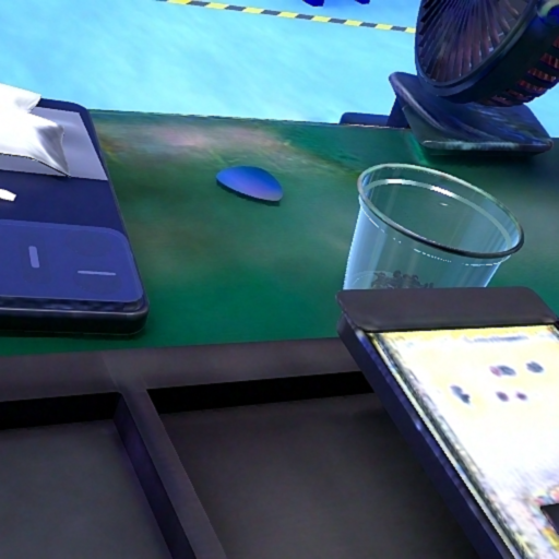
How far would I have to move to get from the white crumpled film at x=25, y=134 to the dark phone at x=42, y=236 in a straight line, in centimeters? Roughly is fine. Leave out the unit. 7
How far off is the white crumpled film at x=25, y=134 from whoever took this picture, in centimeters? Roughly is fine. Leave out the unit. 38
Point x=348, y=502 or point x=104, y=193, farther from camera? point x=104, y=193
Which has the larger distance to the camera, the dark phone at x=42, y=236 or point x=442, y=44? point x=442, y=44
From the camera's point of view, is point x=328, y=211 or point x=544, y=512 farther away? point x=328, y=211
